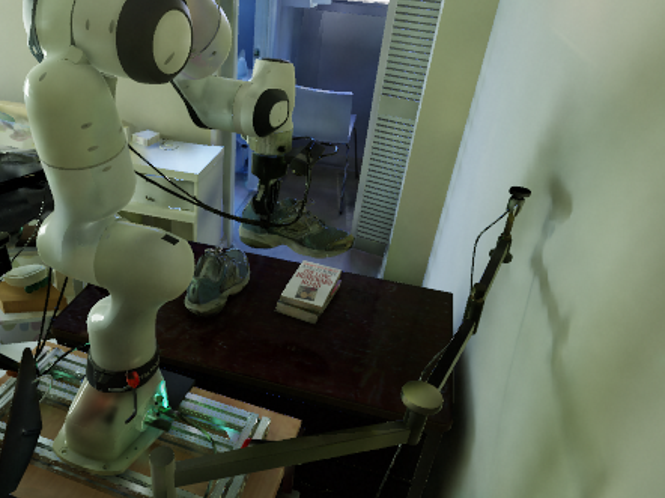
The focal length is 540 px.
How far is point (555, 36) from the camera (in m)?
1.052
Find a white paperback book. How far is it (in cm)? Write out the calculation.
Pixel: (312, 283)
Edge pixels: (291, 279), (332, 291)
Size in the image = √((332 − 291)² + (291 − 279)²) = 43 px
True size ≈ 10.9 cm
Distance = focal length × true size / size in the image = 540 × 10.9 / 43 = 136.9 cm
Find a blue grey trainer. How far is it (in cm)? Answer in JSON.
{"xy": [321, 236], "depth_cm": 119.5}
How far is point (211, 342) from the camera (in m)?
1.217
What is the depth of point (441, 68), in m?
2.150
